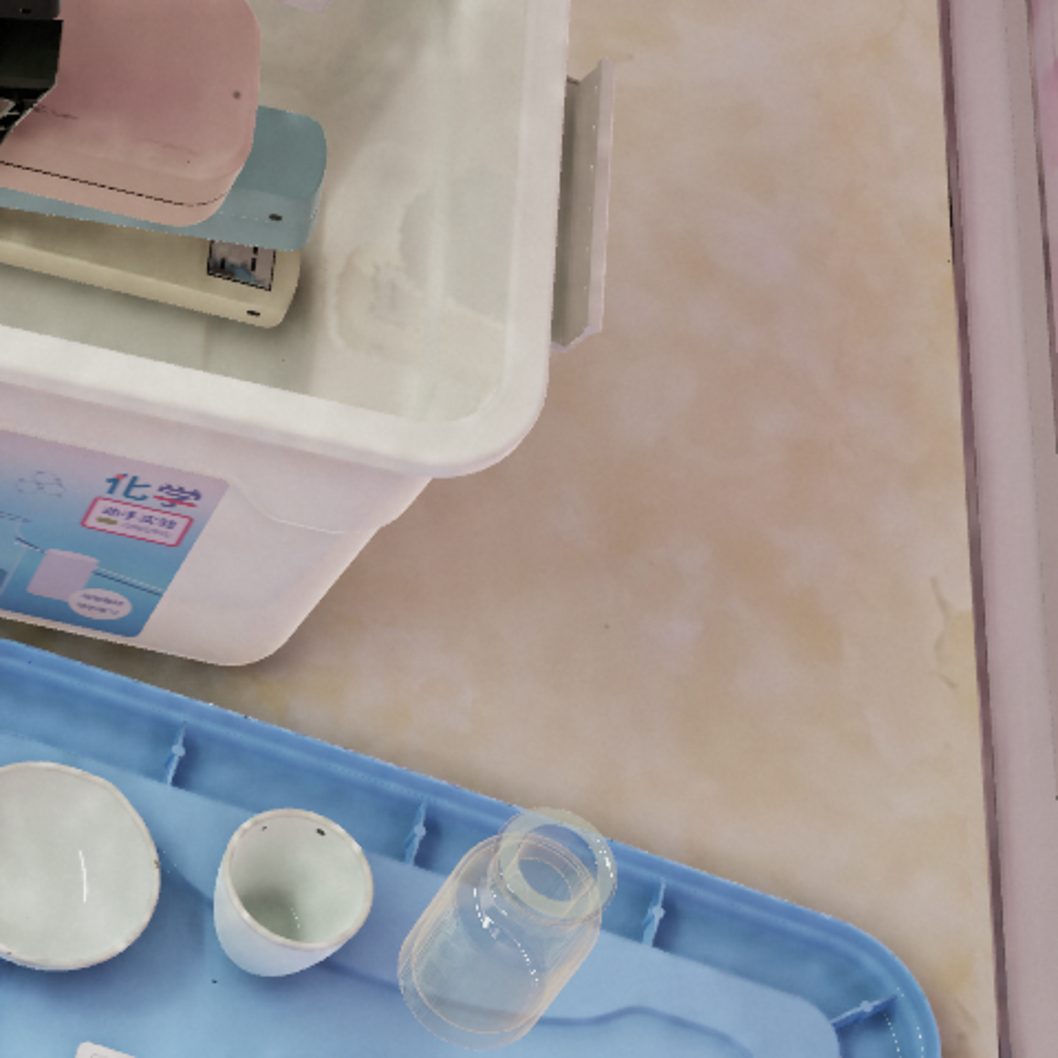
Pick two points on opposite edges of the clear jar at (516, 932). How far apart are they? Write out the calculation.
Actual size: about 4.4 cm
Endpoints: (447, 880), (572, 974)
Size in the image = sqrt((572 - 447)^2 + (974 - 880)^2) = 156 px
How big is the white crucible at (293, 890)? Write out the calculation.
Actual size: about 4.6 cm
Endpoints: (293, 809), (293, 972)
Size in the image = 972 - 809 = 163 px
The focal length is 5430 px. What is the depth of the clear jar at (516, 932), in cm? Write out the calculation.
Distance = focal length * actual size / size in the image = 5430 * 4.4 / 156 = 153.2 cm
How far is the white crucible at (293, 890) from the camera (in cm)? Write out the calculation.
Distance = focal length * actual size / size in the image = 5430 * 4.6 / 163 = 153.2 cm
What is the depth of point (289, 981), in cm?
156.2
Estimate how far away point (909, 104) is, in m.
1.803
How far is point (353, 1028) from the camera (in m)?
1.560
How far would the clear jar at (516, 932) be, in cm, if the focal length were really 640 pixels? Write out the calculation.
Distance = focal length * actual size / size in the image = 640 * 4.4 / 156 = 18.1 cm
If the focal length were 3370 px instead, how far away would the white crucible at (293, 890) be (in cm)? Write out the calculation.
Distance = focal length * actual size / size in the image = 3370 * 4.6 / 163 = 95.1 cm
